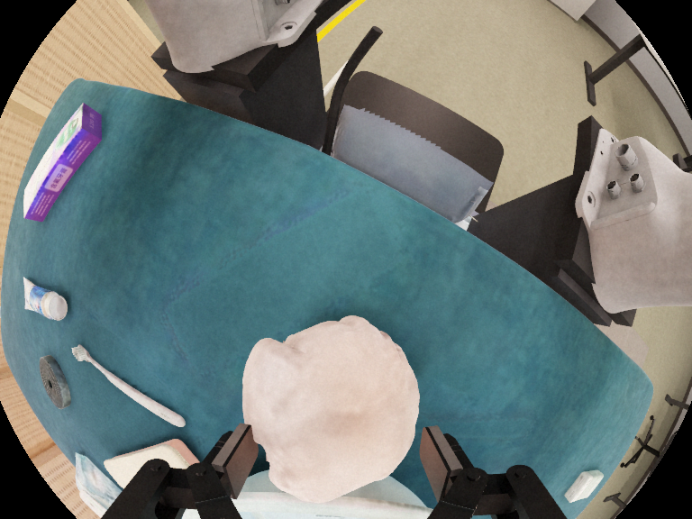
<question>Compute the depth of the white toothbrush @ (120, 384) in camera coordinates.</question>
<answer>17.9 cm</answer>
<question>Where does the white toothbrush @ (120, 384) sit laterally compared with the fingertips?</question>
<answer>24.0 cm left</answer>
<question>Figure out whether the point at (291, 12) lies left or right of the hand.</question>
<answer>left</answer>
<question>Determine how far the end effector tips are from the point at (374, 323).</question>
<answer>9.4 cm</answer>
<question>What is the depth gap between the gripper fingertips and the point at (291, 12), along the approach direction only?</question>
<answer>4.7 cm</answer>
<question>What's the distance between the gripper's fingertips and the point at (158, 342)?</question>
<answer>19.0 cm</answer>
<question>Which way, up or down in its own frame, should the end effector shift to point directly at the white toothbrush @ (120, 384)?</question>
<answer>down</answer>
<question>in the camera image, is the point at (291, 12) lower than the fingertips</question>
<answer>no</answer>
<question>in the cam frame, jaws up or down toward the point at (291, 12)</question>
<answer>up</answer>
